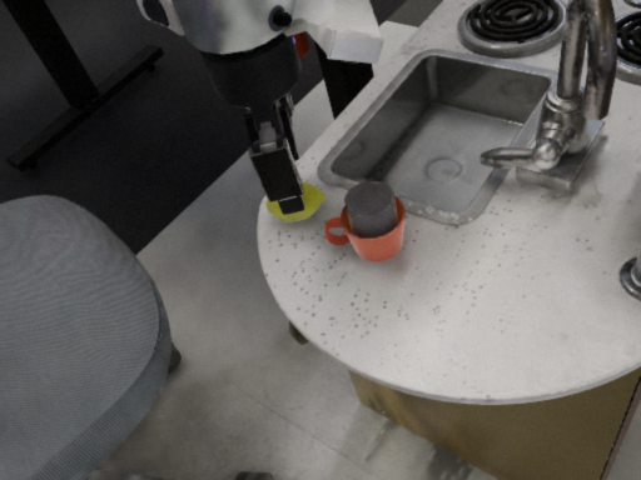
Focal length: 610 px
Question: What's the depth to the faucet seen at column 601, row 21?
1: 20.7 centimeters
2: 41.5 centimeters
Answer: 2

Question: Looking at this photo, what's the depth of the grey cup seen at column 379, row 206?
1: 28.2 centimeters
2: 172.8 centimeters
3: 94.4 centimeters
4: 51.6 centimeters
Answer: 4

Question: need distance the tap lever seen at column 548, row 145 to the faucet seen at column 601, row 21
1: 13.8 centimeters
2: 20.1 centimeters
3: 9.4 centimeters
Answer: 1

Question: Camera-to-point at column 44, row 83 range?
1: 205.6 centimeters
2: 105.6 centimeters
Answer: 1

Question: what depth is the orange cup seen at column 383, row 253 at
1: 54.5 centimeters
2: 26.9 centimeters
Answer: 1

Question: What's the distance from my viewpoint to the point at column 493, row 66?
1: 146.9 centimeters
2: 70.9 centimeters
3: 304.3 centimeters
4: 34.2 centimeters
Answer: 2

